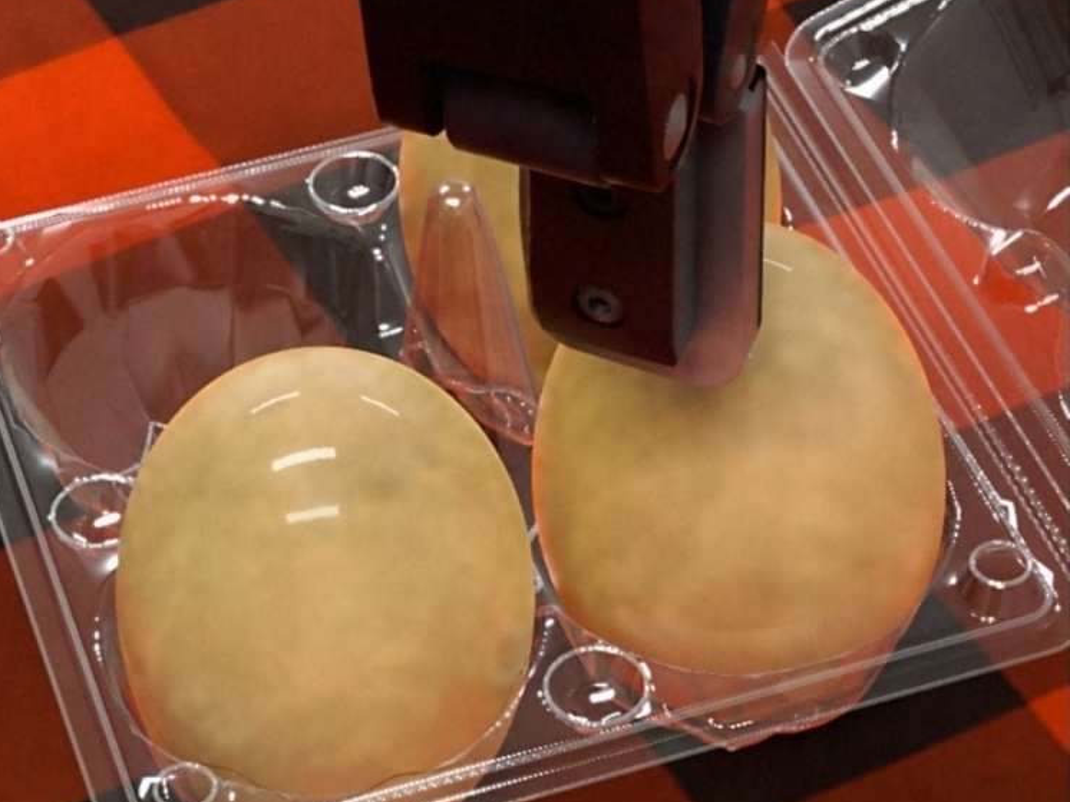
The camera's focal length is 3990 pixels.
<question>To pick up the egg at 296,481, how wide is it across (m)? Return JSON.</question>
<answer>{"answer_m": 0.043}</answer>
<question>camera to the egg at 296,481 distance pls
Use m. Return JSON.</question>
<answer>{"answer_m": 0.399}</answer>
